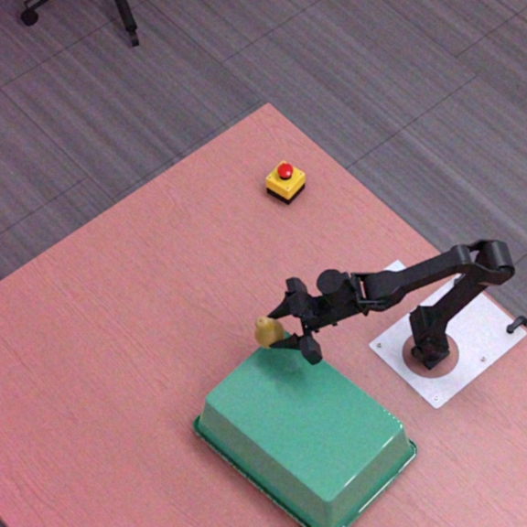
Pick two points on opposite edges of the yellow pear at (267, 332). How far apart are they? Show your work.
Physical span ≈ 6.3 cm
Edge pixels: (254, 332), (284, 332)
Apparent span = 284 - 254 = 30 px
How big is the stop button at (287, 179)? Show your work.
Physical span ≈ 8.7 cm
Edge pixels: (276, 198), (295, 167)
Apparent span = √((295 - 276)² + (198 - 167)²) = 36 px
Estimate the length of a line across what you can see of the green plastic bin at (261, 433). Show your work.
Physical span ≈ 40.2 cm
Edge pixels: (232, 371), (378, 496)
Apparent span = √((378 - 232)² + (496 - 371)²) = 192 px
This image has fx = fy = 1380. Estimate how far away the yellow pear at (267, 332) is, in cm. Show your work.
Depth = focal length · physical span / apparent span = 1380 · 6.3 / 30 = 289.8 cm
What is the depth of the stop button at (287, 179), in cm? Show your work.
Depth = focal length · physical span / apparent span = 1380 · 8.7 / 36 = 333.5 cm
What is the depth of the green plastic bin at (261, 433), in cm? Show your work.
Depth = focal length · physical span / apparent span = 1380 · 40.2 / 192 = 288.9 cm
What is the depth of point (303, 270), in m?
3.203
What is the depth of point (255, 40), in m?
4.609
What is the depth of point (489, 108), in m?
4.460
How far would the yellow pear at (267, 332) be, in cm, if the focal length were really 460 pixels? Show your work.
Depth = focal length · physical span / apparent span = 460 · 6.3 / 30 = 96.6 cm
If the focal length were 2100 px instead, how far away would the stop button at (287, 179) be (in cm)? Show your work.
Depth = focal length · physical span / apparent span = 2100 · 8.7 / 36 = 507.5 cm
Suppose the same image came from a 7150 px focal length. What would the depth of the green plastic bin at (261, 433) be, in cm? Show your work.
Depth = focal length · physical span / apparent span = 7150 · 40.2 / 192 = 1497.0 cm
